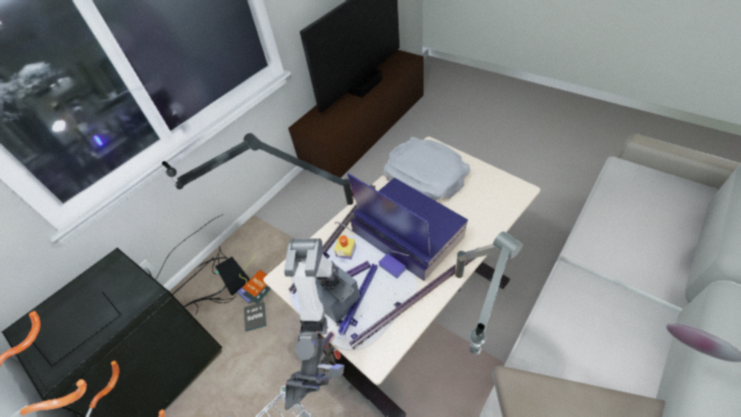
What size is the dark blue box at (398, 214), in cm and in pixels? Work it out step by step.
True span ≈ 46.8 cm
Endpoints: (351, 188), (449, 244)
Span in the image = sqrt((449 - 351)^2 + (244 - 188)^2) = 113 px
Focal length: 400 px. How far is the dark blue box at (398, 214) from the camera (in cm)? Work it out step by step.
Depth = focal length * true span / span in the image = 400 * 46.8 / 113 = 165.7 cm
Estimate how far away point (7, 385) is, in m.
1.823
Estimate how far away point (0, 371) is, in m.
1.899
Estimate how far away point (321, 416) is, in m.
2.147
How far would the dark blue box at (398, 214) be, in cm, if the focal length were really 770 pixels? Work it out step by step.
Depth = focal length * true span / span in the image = 770 * 46.8 / 113 = 318.9 cm
